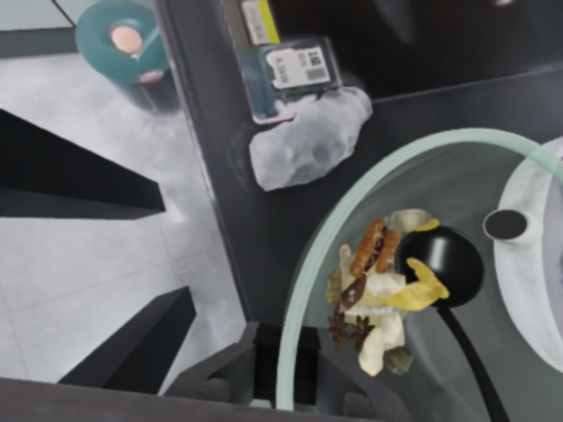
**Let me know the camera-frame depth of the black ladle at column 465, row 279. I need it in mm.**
144 mm

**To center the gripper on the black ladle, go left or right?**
Right

